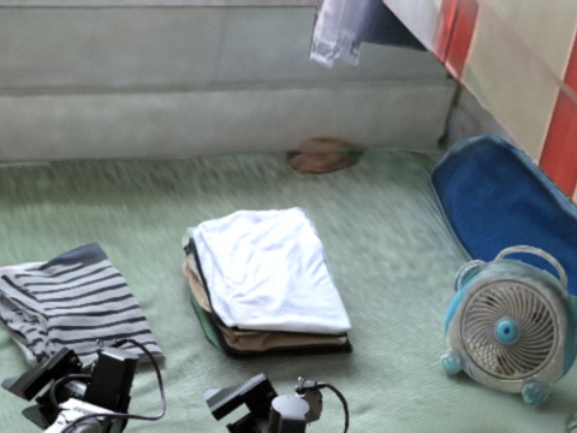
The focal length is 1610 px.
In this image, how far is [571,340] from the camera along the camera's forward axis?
9.957ft

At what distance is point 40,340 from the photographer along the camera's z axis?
297.7cm

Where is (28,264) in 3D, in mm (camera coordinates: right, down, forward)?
(-526, 96, 3261)

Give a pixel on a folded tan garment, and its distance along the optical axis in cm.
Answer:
(236, 345), 306.2 cm

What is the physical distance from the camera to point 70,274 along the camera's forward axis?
3.209 metres

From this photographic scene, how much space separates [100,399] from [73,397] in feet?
0.241

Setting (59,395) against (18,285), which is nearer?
(59,395)

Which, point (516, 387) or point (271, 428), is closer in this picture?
point (271, 428)

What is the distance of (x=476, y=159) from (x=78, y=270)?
1.007 meters

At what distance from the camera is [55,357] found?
2430 mm

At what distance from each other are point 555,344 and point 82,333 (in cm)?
89.6

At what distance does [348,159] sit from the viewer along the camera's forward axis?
380.8 cm

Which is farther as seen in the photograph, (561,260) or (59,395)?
(561,260)

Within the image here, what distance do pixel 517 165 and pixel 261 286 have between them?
76.4 cm

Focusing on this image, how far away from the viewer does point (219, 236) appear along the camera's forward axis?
3.237m

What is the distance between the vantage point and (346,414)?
2512mm

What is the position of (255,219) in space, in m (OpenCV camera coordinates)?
(-0.068, 0.006, 3.293)

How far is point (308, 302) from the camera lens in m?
3.140
